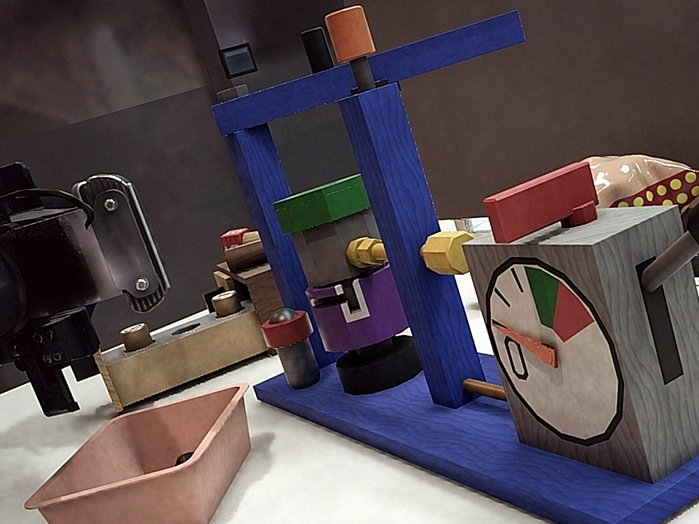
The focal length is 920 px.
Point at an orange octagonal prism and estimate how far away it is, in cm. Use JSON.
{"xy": [351, 45], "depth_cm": 50.1}
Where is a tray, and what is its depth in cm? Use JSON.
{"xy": [134, 504], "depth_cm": 51.4}
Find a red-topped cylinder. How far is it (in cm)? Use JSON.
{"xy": [291, 346], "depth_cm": 67.1}
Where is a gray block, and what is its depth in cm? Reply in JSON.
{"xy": [575, 376], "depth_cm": 41.0}
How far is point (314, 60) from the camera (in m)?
0.665
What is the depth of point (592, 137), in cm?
92.0
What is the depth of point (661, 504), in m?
0.385
